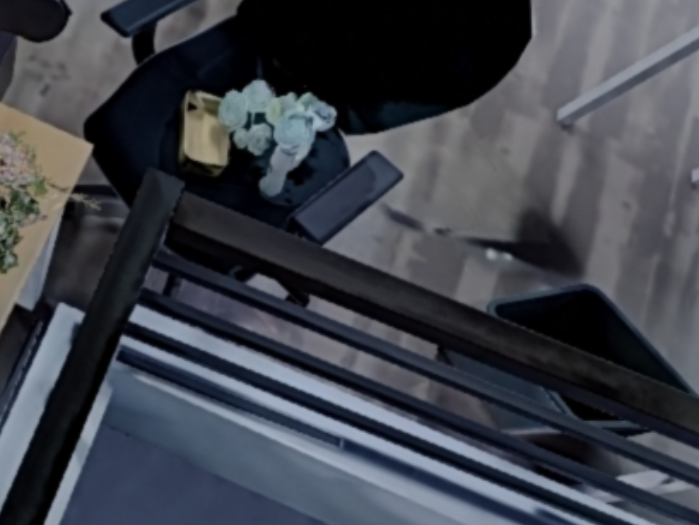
Relative to the camera, the flowers at (x=298, y=137) sits at a depth of 2.28 meters.
Relative to the camera, the spot at (x=257, y=117) sits at a depth of 2.47 meters.
Relative to the camera, the spot at (x=306, y=358) sits at a depth of 2.09 meters.
Relative to the camera, the spot at (x=457, y=50) sits at a depth of 2.35 meters.
Relative to the camera, the spot at (x=293, y=62) sits at a depth of 2.48 meters.
Relative to the camera, the spot at (x=600, y=476) sits at a depth of 2.21 meters.
